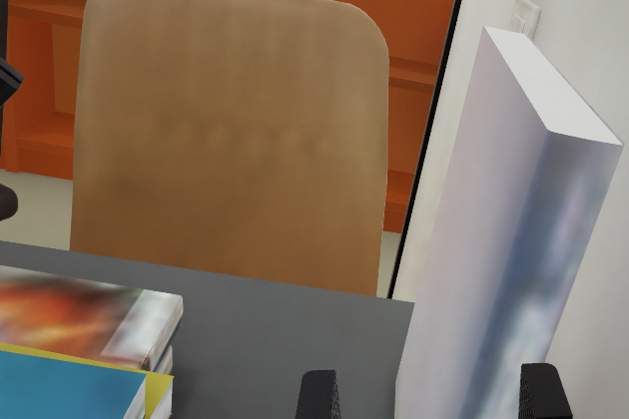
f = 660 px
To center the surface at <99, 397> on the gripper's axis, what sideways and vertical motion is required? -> left 111 mm; down 50 mm
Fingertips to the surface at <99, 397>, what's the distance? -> 135 mm
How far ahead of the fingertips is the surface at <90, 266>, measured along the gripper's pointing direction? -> 293 mm
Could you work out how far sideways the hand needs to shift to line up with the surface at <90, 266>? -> left 226 mm
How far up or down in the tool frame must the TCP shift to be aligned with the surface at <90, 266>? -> down 131 mm
